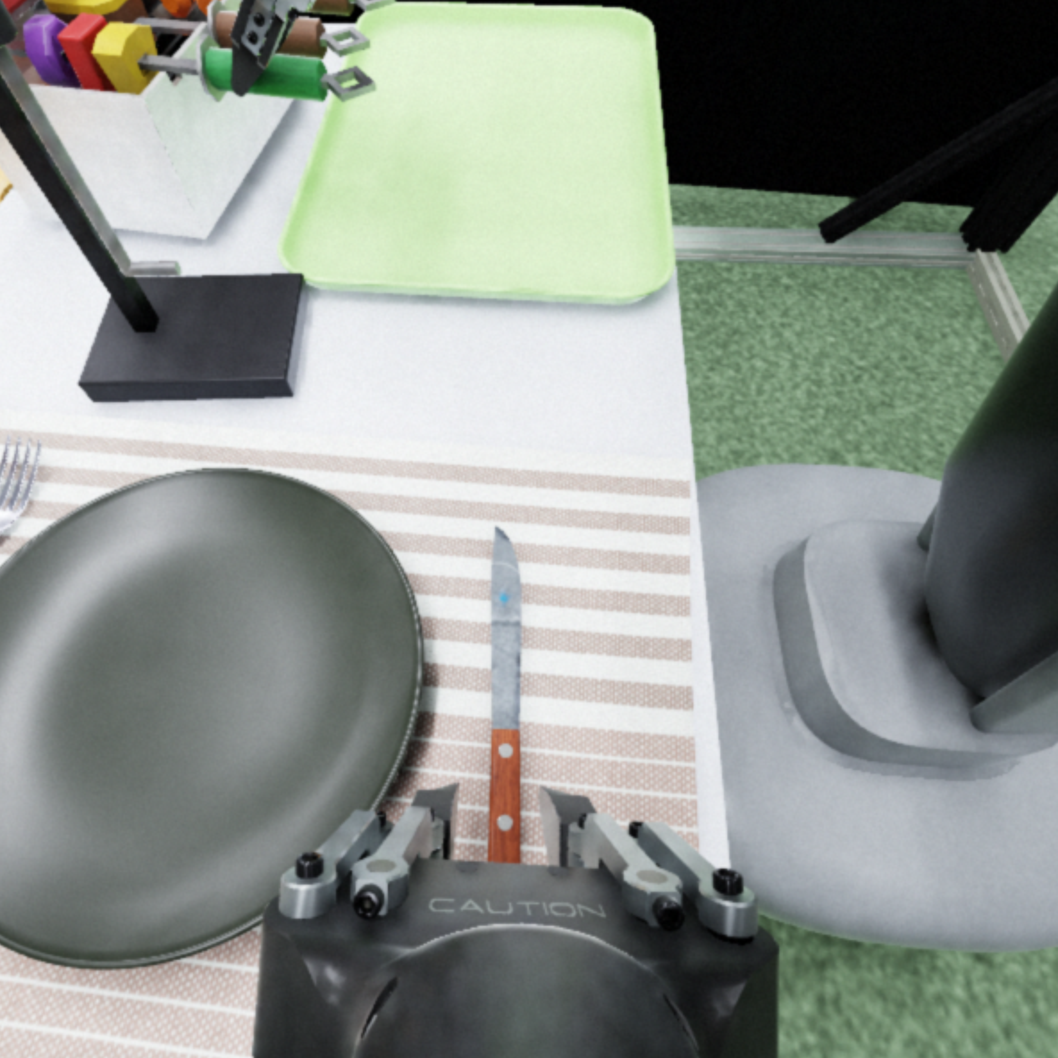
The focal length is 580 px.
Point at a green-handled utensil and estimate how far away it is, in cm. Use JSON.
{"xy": [288, 79], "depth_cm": 33.0}
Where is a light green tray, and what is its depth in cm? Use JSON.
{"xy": [483, 118], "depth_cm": 46.9}
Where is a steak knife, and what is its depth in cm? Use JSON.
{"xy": [510, 737], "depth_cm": 24.3}
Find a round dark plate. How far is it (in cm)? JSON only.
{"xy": [59, 772], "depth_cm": 24.0}
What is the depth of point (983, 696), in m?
0.53
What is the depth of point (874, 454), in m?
1.07
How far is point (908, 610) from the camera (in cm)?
57.0
